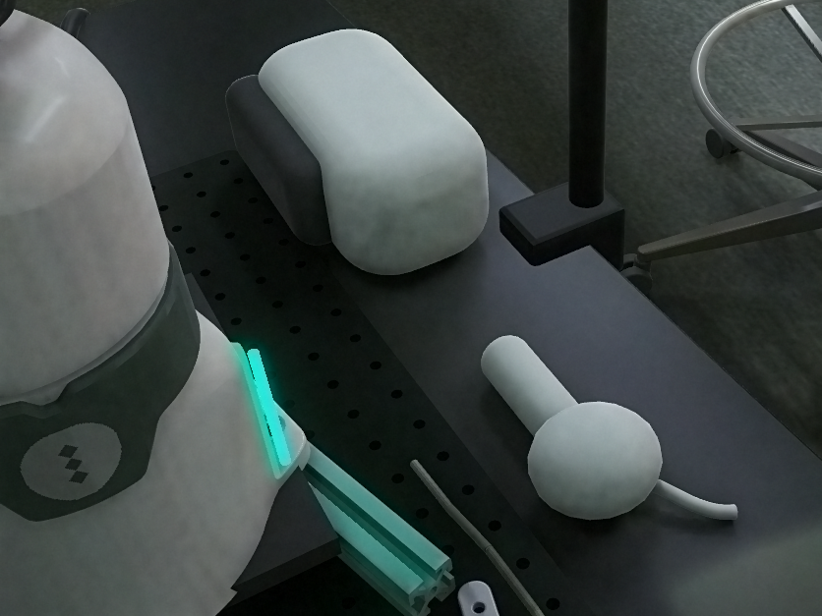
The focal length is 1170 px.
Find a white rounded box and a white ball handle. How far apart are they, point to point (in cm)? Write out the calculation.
White rounded box: pixel (347, 96), depth: about 69.9 cm
White ball handle: pixel (595, 474), depth: about 53.7 cm
Gap in the image plane: about 23.5 cm
Depth gap = 69.9 - 53.7 = 16.2 cm
Distance = sqrt(gap in the image plane^2 + depth gap^2) = sqrt(23.5^2 + 16.2^2) = 28.5 cm
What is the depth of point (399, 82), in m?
0.709
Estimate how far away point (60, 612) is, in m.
0.450
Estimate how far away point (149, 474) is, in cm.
43.9
